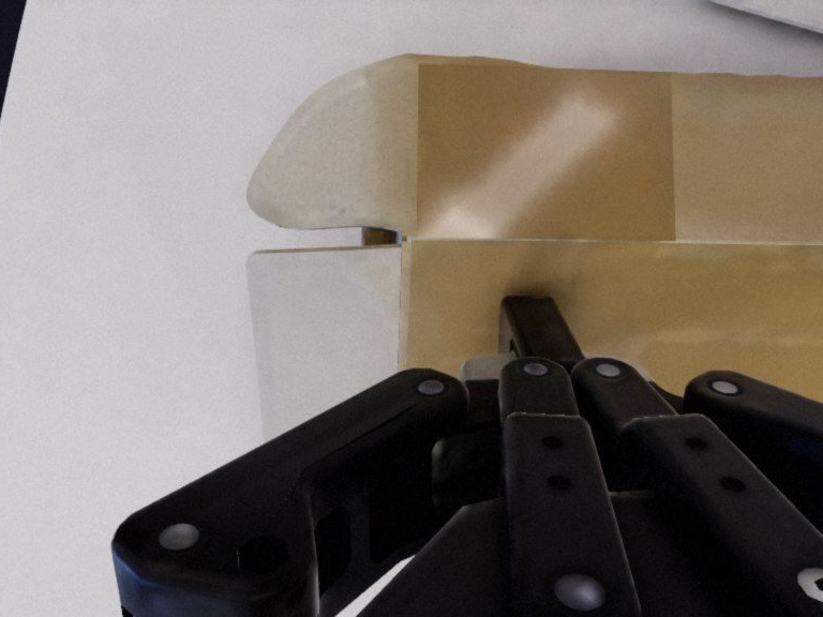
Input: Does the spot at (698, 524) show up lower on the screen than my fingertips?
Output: Yes.
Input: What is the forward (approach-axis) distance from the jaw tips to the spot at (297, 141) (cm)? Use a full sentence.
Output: Along where the gripper points, the separation between its tips and the spot at (297, 141) is 1.6 cm.
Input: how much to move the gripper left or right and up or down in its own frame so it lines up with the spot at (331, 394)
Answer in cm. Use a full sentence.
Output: To center the spot at (331, 394) on the tool axis, the gripper moves 4.7 cm left and 2.1 cm down.
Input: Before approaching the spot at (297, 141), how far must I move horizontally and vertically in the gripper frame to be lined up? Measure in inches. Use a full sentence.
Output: In the end effector's frame, pointing the fingers straight at the spot at (297, 141) calls for a shift of 2.0 in left and 1.7 in up.
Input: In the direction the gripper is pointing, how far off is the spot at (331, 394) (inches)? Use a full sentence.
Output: Only counting the approach direction, the spot at (331, 394) is forward of the fingertip plane by 0.5 in.
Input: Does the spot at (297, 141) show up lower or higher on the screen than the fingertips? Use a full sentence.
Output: In the picture, the spot at (297, 141) appears higher than the fingertips.
